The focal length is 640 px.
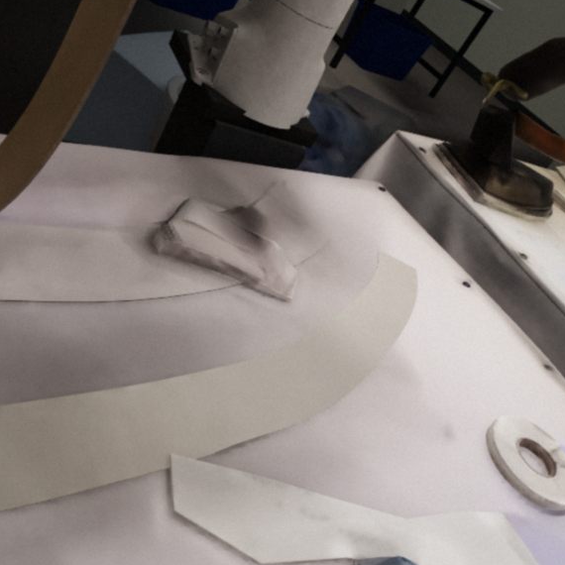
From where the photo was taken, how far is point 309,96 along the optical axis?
88.1 cm

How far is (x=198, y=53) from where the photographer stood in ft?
2.912

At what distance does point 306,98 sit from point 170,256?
0.417 m

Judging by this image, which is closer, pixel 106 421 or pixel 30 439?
pixel 30 439

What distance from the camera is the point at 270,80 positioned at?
2.652ft

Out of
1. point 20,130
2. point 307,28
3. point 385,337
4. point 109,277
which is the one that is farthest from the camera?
point 307,28

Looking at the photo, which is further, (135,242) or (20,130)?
(135,242)

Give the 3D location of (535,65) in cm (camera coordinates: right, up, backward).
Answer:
(32.5, 27.8, -81.5)

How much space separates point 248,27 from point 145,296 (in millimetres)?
449

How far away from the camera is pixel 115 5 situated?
0.217 meters

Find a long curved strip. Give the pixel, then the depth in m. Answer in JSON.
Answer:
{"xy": [47, 463], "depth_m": 0.355}

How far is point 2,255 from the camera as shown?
0.454 m

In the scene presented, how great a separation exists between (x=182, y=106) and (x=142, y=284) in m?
0.473

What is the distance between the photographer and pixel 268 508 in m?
0.402

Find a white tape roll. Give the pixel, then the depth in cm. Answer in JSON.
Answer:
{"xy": [552, 495], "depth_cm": 54.5}

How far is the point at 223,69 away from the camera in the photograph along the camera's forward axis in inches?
32.04

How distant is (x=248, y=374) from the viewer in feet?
1.600

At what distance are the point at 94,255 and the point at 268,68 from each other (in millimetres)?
410

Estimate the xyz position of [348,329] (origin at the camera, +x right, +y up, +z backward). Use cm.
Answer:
(6.2, -4.4, -60.0)
